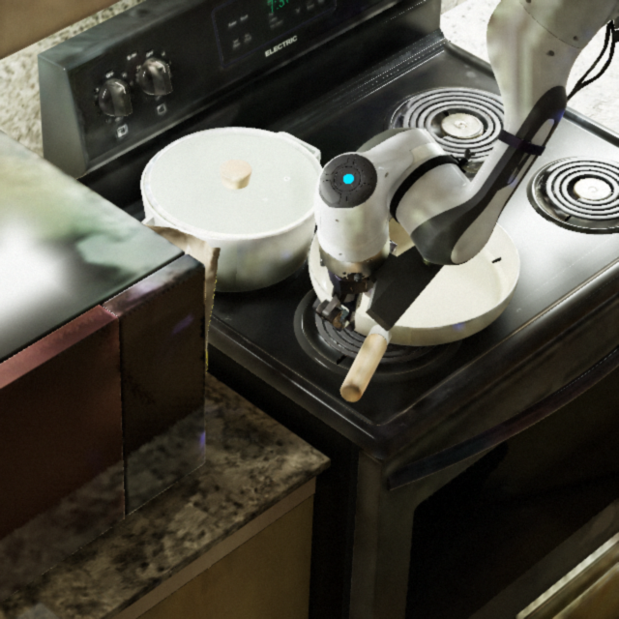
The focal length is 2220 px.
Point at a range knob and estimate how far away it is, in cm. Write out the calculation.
Location: (158, 74)
Edge pixels: (152, 58), (156, 95)
Apparent span = sqrt((156 - 152)^2 + (95 - 58)^2) = 37 px
Actual span ≈ 5.2 cm
Depth = focal length * actual span / apparent span = 2220 * 5.2 / 37 = 312.0 cm
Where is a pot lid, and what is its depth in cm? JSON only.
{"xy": [231, 197], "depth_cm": 299.0}
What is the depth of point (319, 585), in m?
3.08
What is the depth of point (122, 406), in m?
2.65
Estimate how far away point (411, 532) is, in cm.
298.8
